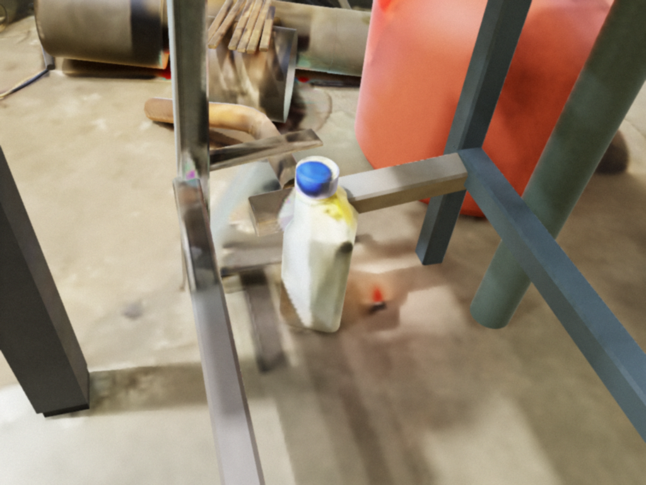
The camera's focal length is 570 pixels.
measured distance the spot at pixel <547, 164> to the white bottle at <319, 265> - 0.22 meters
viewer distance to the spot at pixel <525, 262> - 0.49 meters
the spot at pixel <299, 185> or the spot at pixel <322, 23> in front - the spot at pixel <299, 185>
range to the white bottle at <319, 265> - 0.53 meters
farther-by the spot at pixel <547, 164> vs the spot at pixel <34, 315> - 0.08 meters
